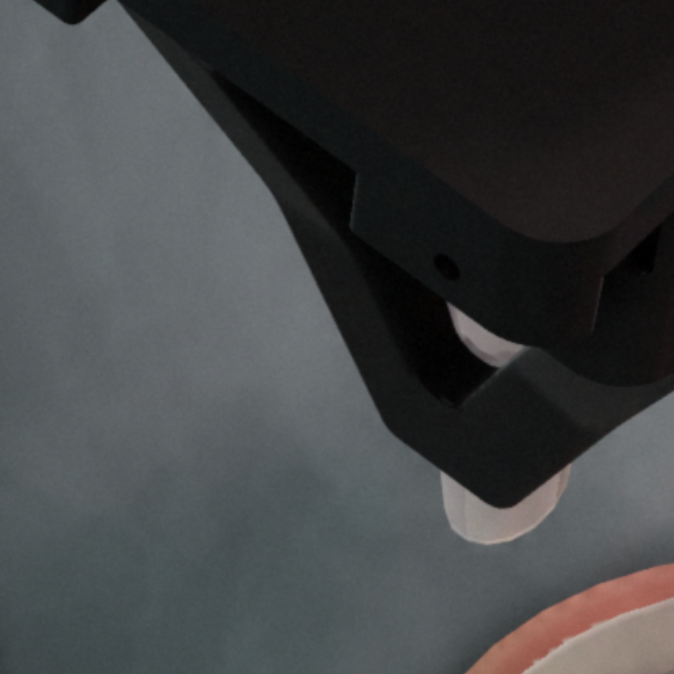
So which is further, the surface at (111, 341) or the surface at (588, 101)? The surface at (111, 341)
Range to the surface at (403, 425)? 530 mm
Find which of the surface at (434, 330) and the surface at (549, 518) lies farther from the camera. The surface at (549, 518)
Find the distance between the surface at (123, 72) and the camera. 654 mm
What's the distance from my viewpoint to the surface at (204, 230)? 639 mm
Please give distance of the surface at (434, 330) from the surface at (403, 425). 13 mm
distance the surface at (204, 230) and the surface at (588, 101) 212 mm
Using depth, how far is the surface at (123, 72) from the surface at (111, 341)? 39 mm
